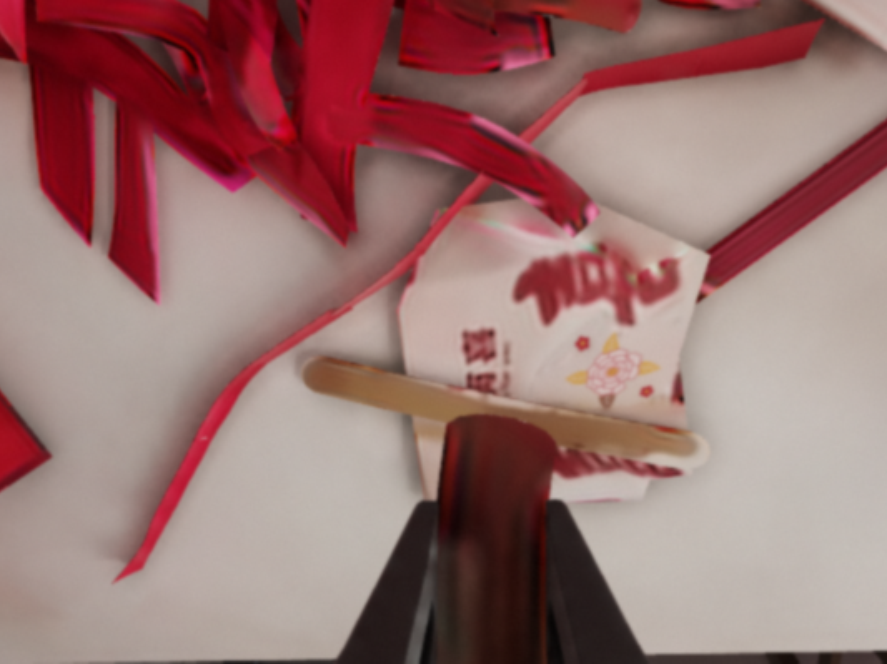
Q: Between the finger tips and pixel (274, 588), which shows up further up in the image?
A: the finger tips
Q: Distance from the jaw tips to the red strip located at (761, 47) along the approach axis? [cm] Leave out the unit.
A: 14.0
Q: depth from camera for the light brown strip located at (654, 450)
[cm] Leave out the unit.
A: 21.6
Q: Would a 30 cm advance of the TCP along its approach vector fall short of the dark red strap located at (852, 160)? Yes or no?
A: no
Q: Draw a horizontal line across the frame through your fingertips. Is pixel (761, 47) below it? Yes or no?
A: no
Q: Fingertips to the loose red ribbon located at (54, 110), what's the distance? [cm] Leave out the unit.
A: 19.9
